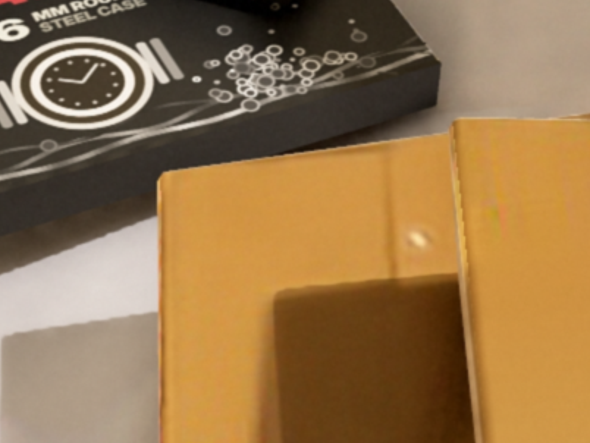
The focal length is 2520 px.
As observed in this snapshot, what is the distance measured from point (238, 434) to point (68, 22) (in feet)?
0.570

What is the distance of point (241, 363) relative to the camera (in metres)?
0.577

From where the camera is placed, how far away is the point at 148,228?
0.687m

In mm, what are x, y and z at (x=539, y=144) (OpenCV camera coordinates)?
(52, -16, 537)

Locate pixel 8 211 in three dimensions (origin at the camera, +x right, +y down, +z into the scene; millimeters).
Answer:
(-75, -2, 654)

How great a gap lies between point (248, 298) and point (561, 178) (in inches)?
3.64

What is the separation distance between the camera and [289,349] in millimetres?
578

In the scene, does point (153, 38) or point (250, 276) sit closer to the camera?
point (250, 276)

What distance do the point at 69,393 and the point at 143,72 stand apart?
0.092 m

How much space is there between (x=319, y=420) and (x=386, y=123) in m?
0.156

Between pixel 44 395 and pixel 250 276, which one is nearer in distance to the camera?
pixel 250 276

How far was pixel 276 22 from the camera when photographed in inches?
27.52

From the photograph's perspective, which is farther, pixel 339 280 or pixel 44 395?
pixel 44 395

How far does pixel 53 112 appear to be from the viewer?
669mm

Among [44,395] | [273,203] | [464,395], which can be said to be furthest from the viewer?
[44,395]

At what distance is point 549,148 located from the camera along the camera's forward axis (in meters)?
0.536

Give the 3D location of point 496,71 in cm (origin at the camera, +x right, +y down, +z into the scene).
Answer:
(5.7, -4.2, 70.9)

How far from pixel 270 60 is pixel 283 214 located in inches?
3.70

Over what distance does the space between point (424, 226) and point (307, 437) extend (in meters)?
0.066

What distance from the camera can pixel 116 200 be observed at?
26.37 inches

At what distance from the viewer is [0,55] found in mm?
684

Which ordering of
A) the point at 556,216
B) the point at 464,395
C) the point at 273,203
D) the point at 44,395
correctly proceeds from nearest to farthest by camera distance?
the point at 556,216 → the point at 464,395 → the point at 273,203 → the point at 44,395

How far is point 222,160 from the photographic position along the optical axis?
2.225 ft
